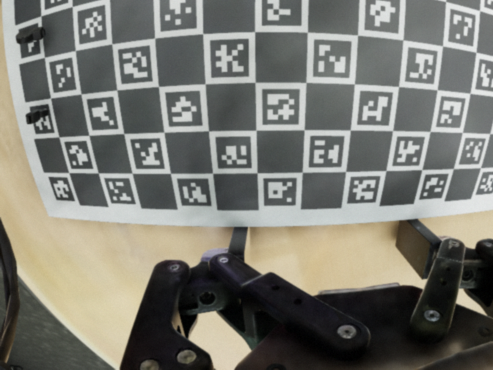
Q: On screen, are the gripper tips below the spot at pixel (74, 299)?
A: no
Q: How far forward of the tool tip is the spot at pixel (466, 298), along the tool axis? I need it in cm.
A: roughly 1.0 centimeters
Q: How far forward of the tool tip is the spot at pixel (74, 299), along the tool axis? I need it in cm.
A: roughly 0.8 centimeters
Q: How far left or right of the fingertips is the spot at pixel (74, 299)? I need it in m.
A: left: 0.199 meters
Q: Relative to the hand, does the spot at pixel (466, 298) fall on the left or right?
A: right
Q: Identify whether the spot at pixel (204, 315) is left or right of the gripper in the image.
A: left
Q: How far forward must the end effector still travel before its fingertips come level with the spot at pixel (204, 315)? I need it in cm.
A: roughly 0.7 centimeters
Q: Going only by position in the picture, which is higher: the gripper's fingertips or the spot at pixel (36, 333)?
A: the gripper's fingertips
